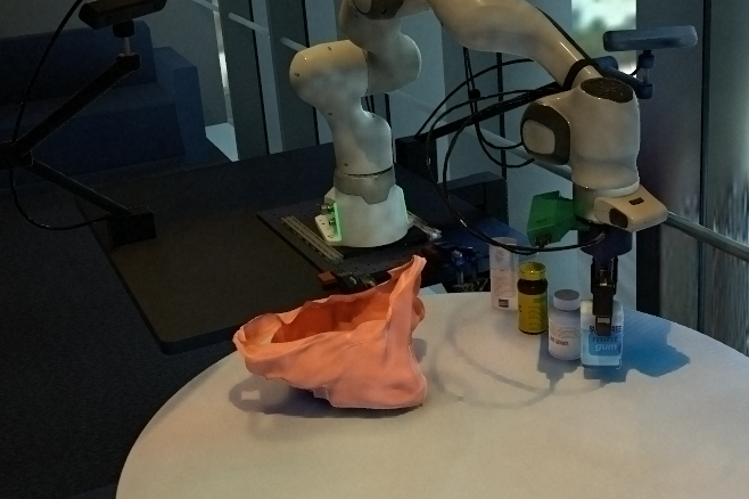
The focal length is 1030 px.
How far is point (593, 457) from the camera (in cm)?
130.6
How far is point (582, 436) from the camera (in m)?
1.35
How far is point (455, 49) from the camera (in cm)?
329.6
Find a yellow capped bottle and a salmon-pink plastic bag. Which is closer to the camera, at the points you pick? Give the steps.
Yellow capped bottle: pixel (528, 311), depth ≈ 160.7 cm
Salmon-pink plastic bag: pixel (343, 365), depth ≈ 139.6 cm
Comparison: 139.6 < 160.7
Answer: salmon-pink plastic bag
